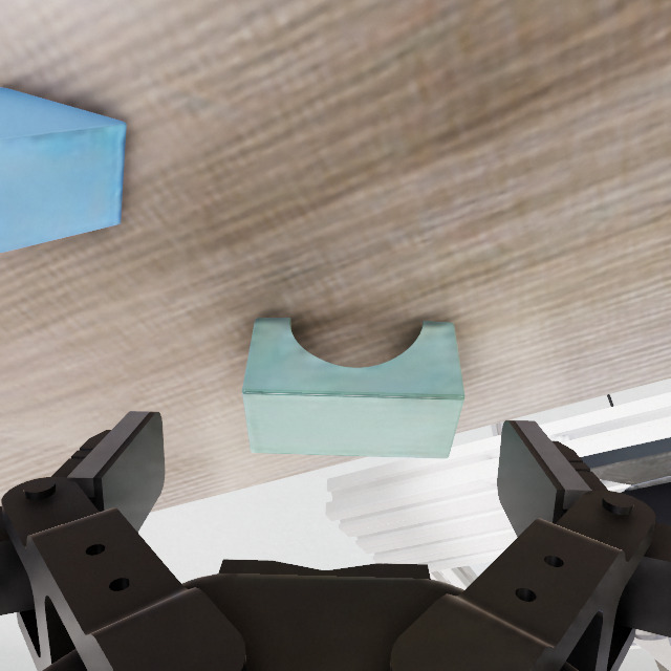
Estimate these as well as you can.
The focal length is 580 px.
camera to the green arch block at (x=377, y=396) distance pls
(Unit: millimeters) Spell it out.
One hundred fifty-seven millimetres

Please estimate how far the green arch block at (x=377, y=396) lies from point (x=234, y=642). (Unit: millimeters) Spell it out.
One hundred millimetres

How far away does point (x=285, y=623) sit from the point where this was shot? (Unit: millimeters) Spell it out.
Seventy-five millimetres

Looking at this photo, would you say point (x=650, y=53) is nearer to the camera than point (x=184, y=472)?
Yep

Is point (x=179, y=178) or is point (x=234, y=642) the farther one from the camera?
Point (x=179, y=178)

